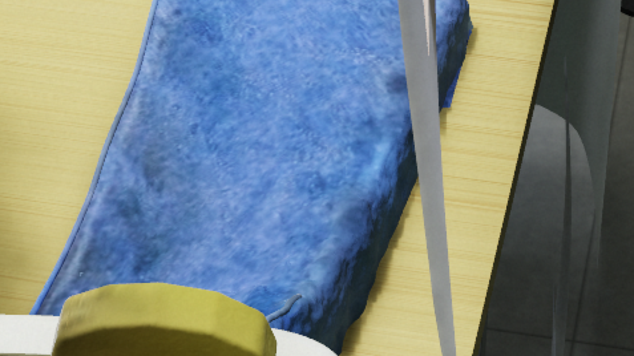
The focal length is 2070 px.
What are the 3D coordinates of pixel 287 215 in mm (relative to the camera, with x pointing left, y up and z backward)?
(16, -20, -1106)

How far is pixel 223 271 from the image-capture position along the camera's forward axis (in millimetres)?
1084

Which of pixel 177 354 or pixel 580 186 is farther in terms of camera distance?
pixel 580 186

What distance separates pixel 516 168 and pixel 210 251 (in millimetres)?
200

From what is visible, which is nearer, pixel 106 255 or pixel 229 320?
pixel 229 320

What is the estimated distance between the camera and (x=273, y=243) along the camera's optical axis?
109.1cm

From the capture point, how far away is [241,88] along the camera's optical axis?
119.9 centimetres

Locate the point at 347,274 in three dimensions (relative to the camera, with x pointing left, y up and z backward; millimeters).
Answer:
(-16, -50, -1074)

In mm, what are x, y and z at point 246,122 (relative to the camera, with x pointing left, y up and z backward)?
(40, 31, -1176)

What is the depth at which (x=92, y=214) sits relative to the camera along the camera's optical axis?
3.788 feet

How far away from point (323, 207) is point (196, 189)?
0.280ft

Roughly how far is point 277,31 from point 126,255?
0.183 meters

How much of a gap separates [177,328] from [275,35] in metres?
0.458

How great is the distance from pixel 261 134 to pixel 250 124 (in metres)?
0.012

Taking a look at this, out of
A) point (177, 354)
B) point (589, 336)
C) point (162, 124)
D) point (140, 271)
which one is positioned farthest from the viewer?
point (589, 336)

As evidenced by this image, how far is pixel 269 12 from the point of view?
1.238 meters

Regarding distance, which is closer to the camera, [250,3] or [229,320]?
[229,320]

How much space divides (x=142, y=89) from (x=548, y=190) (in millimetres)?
1151

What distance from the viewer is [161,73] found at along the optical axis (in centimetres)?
122.6

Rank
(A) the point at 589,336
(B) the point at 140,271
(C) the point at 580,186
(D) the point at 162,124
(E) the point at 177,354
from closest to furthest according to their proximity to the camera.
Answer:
(E) the point at 177,354
(B) the point at 140,271
(D) the point at 162,124
(A) the point at 589,336
(C) the point at 580,186

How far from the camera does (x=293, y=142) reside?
3.785 feet

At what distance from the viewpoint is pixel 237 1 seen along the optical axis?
4.093 ft

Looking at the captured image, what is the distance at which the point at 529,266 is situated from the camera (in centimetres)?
221.5
